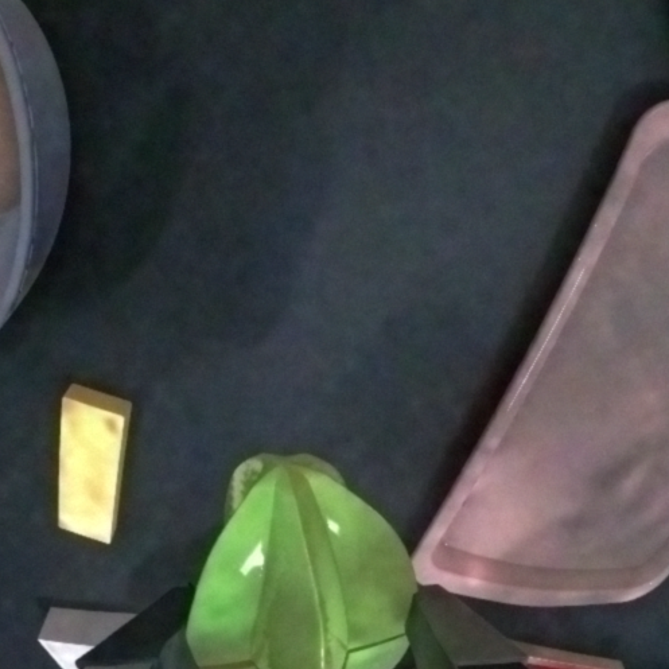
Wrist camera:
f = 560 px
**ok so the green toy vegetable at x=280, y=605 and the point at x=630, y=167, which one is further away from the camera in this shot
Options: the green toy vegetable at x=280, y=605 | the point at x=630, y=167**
the point at x=630, y=167

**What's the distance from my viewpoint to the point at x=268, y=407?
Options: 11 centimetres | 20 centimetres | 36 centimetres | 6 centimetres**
20 centimetres

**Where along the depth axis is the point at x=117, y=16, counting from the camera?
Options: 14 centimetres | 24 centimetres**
14 centimetres

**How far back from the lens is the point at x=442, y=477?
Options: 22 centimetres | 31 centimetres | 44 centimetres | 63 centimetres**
22 centimetres

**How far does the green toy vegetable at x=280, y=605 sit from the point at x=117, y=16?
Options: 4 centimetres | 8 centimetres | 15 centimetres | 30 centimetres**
15 centimetres

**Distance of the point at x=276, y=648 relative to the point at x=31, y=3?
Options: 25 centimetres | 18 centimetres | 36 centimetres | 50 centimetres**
18 centimetres

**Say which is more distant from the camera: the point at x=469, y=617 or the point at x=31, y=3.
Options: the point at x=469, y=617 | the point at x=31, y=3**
the point at x=31, y=3

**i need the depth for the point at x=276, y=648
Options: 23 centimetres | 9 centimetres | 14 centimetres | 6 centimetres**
9 centimetres

